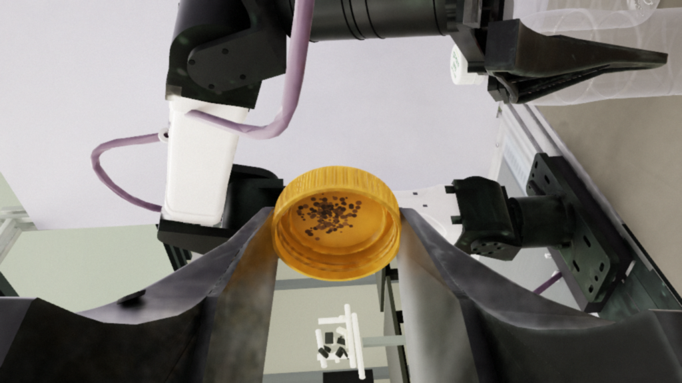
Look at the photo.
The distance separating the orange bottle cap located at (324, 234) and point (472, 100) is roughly 28.1 inches.
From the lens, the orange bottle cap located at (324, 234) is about 6.1 inches away.
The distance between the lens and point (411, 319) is 5.0 inches.
